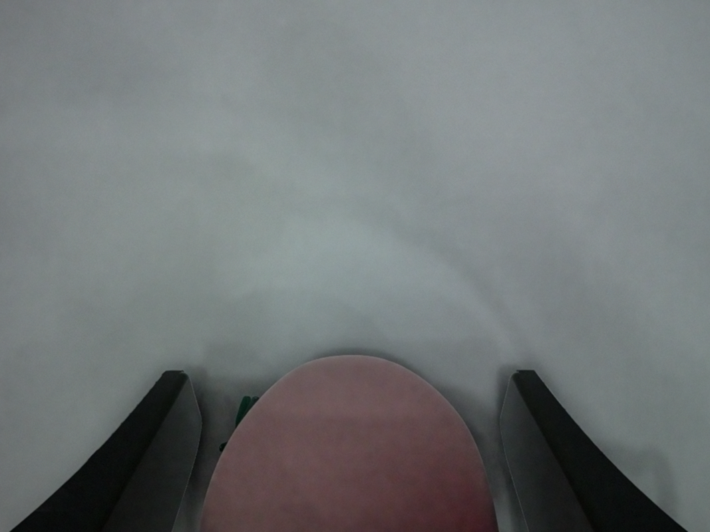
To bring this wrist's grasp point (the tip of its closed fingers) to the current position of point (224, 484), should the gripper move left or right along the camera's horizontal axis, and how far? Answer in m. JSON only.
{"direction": "left", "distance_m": 0.022}

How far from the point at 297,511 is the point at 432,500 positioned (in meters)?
0.024

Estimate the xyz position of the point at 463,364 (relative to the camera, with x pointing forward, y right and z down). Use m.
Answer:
(0.142, 0.031, 0.028)

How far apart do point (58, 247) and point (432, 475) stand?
0.414ft

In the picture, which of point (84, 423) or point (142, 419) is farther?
point (84, 423)

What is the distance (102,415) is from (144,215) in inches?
2.31

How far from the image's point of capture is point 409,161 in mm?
154

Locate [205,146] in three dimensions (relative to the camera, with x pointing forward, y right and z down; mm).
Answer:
(155, -47, -37)

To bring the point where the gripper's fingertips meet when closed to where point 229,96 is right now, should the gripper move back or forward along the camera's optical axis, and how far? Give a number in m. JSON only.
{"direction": "forward", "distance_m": 0.027}

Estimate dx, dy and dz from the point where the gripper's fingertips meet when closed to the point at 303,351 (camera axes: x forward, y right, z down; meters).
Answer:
(0.011, -0.014, -0.010)

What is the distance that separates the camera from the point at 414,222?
15.0 cm

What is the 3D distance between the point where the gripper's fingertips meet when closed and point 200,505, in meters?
0.051

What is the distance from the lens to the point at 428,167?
15.4 cm

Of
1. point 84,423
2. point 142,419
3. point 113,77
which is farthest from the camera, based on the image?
point 113,77

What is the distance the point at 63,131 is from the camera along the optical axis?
0.157m

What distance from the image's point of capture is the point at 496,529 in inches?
4.10

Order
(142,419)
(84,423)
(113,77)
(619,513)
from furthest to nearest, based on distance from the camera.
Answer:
(113,77)
(84,423)
(142,419)
(619,513)

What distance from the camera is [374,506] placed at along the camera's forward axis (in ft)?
0.279

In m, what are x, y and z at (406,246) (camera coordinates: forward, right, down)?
(0.149, 0.015, -0.006)

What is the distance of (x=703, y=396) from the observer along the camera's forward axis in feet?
0.459

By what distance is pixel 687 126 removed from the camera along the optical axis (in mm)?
157

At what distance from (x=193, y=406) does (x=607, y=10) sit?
179 mm

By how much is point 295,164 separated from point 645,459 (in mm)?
131

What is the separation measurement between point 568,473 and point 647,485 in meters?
0.058

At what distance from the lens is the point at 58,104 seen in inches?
6.24

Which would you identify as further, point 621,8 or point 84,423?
point 621,8

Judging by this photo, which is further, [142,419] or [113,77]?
[113,77]
